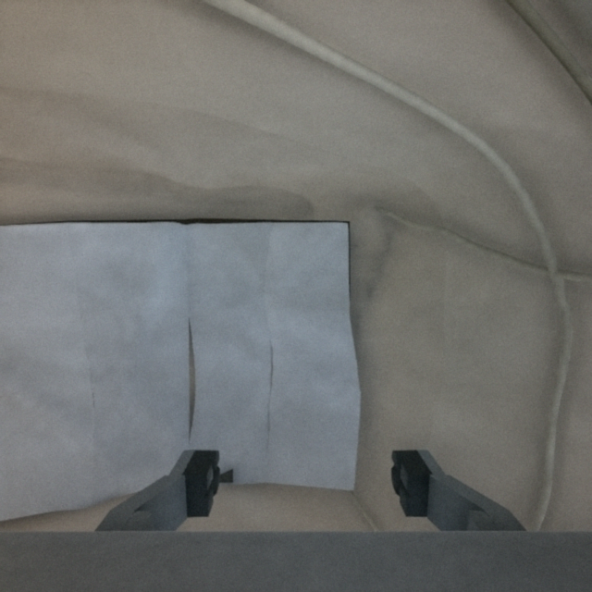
(1) How far are the surface at 437,495 and the surface at 333,562 from each other? A rough figure will do.
Solution: 6 cm
(2) Say the depth of the surface at 333,562. A rough figure will do.
Solution: 7 cm
(3) How far back from the lens is the surface at 165,52? A rough figure will do.
Solution: 6 cm
(4) Of the two, the surface at 19,214 and the surface at 437,495, which is closest to the camera?
Solution: the surface at 437,495
(5) What's the camera depth reading for the surface at 358,269? A rough figure will do.
Solution: 17 cm
(6) Estimate the camera's range to the surface at 11,277. A rough figure will do.
Solution: 15 cm
